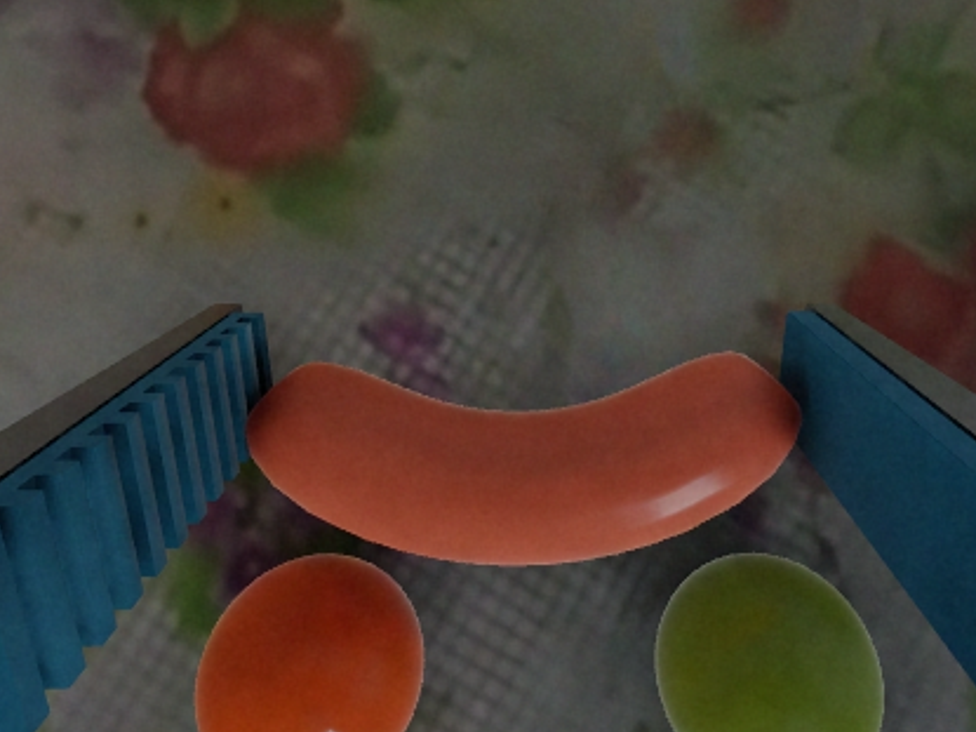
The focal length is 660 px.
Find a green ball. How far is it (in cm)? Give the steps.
Position in the image: (741, 667)
Edge pixels: (672, 726), (865, 630)
Apparent size = sqrt((865 - 672)**2 + (726 - 630)**2) = 216 px
Real size ~ 3.1 cm
Depth = focal length * real size / apparent size = 660 * 3.1 / 216 = 9.5 cm
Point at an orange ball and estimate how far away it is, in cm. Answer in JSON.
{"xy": [311, 636], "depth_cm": 8.9}
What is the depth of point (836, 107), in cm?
13.0
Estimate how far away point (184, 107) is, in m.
0.131
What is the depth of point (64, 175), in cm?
12.9
